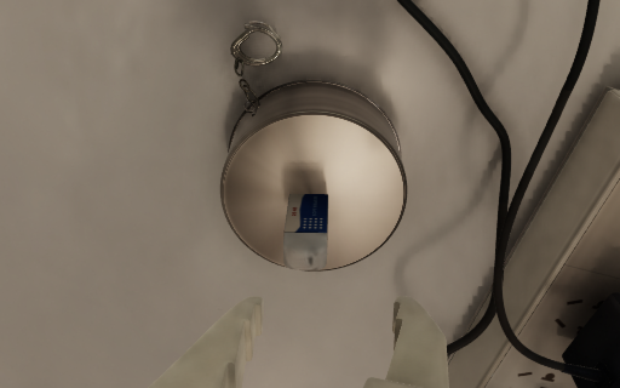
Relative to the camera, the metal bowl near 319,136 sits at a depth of 209 mm.
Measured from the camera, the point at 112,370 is 326 mm away.
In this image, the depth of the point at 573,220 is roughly 227 mm.
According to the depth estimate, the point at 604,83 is 229 mm from the camera.
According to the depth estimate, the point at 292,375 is 323 mm from the camera.
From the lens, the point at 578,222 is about 224 mm away.
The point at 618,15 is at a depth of 215 mm.
